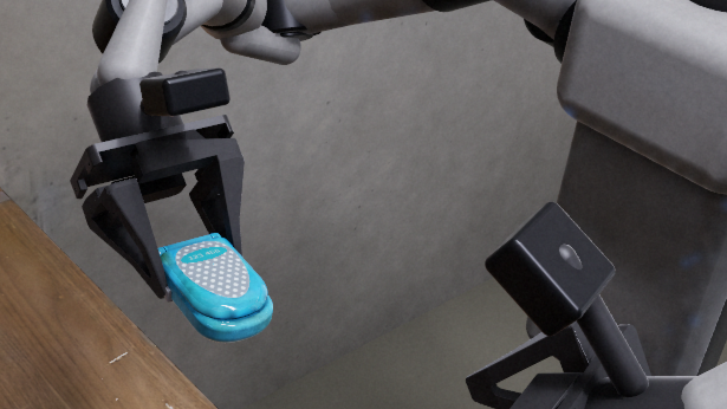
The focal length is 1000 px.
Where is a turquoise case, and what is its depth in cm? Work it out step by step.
Pixel: (201, 264)
Edges: (184, 316), (242, 257)
Size in pixels = sqrt((242 - 184)^2 + (316 - 257)^2) = 83 px
Real size: about 5.5 cm
Distance from the camera = focal length * real size / size in pixels = 1000 * 5.5 / 83 = 66.3 cm
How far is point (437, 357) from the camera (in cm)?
232.5
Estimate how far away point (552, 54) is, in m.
2.291
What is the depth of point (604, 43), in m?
0.843
